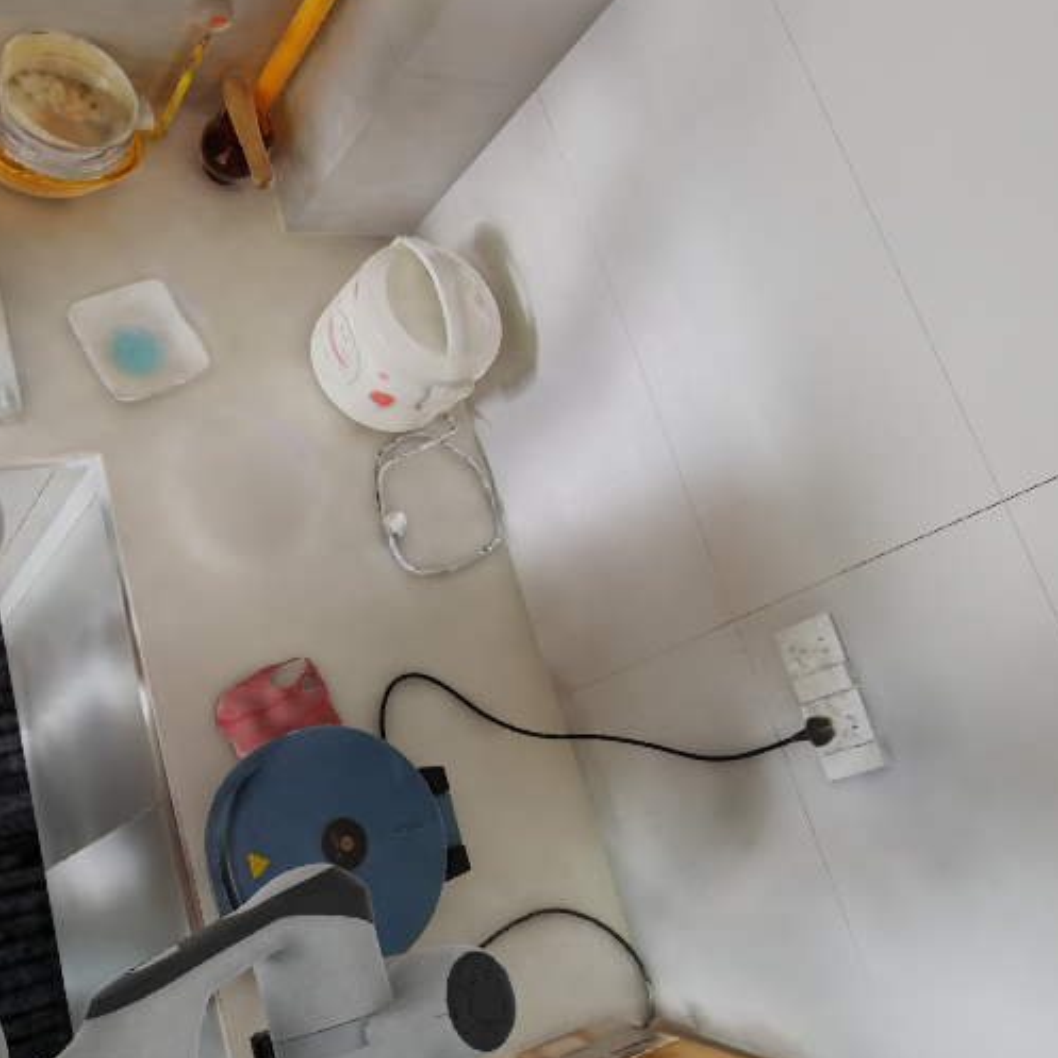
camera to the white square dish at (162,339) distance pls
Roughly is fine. 1.8m
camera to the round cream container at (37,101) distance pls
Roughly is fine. 1.8m
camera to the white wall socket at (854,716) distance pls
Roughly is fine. 1.4m
